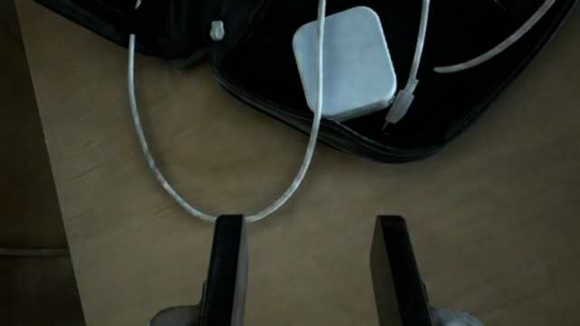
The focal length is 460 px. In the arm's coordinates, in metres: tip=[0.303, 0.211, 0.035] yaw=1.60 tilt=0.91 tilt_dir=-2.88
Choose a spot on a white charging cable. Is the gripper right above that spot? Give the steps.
White charging cable: pixel (320, 74)
Where the gripper would land: (365, 238)
Gap right in the image ≈ -0.011 m
Gap up in the image ≈ 0.072 m
Image right, in the arm's axes = (cos(yaw), sin(yaw)) = (cos(1.60), sin(1.60)) = (-0.029, 1.000)
Image up, in the arm's axes = (-sin(yaw), cos(yaw)) = (-1.000, -0.029)
Move = gap right × image right + gap up × image up = -0.011 × (-0.029, 1.000) + 0.072 × (-1.000, -0.029) = (-0.072, -0.013) m
New position = tip + move = (0.303, 0.211) + (-0.072, -0.013) = (0.231, 0.198) m
Distance to move = √((-0.072)² + (-0.013)²) = 0.073 m
Lined up (within 0.02 m)? 0.073 ≥ 0.02, so no
